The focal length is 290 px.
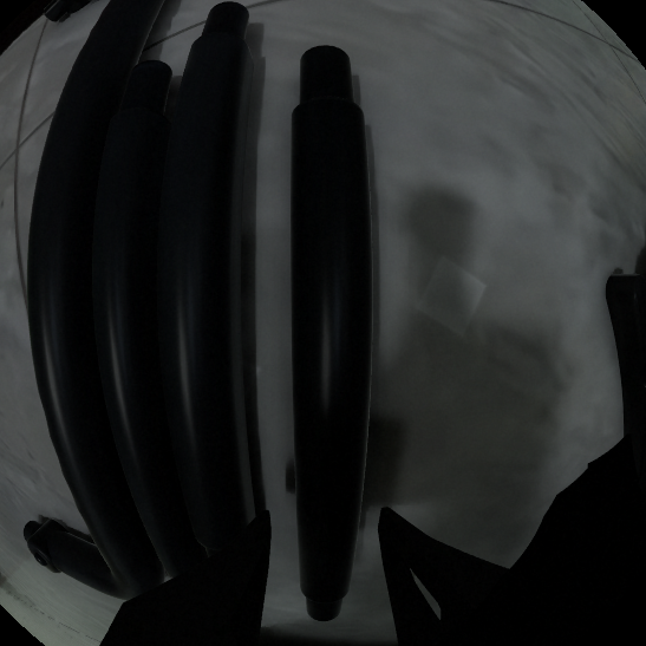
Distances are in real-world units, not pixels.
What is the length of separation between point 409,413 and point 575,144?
198 mm

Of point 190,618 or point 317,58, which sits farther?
point 317,58

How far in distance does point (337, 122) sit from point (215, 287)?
0.224 ft

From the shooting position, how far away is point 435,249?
0.370 feet

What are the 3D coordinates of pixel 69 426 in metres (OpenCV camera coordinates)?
(-0.104, 0.044, 0.081)

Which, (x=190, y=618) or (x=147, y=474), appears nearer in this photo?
(x=190, y=618)

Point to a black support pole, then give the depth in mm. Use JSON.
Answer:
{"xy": [318, 428], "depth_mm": 90}

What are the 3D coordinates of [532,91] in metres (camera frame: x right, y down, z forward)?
(0.133, -0.142, 0.105)

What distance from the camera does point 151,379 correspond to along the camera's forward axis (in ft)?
0.308

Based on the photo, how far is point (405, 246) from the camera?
0.112 meters

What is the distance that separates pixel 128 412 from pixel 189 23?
0.707 ft

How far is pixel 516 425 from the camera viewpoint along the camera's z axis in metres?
0.124

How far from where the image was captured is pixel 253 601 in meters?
0.064

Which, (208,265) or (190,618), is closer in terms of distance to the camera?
(190,618)

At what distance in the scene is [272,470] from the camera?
120 millimetres

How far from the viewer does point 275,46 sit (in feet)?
0.323

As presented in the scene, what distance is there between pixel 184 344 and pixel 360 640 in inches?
11.73

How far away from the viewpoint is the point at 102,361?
3.34 inches
